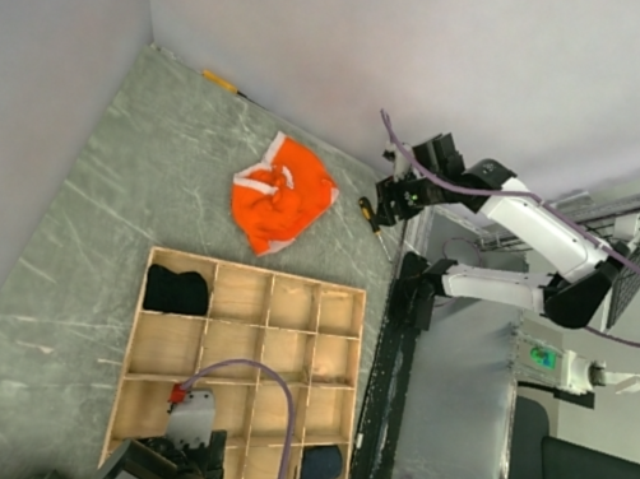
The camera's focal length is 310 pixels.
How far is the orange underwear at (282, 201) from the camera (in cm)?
66.6
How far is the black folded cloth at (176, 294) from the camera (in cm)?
56.1
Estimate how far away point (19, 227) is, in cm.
45.7
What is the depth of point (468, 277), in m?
0.630
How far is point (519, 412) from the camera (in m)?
1.400
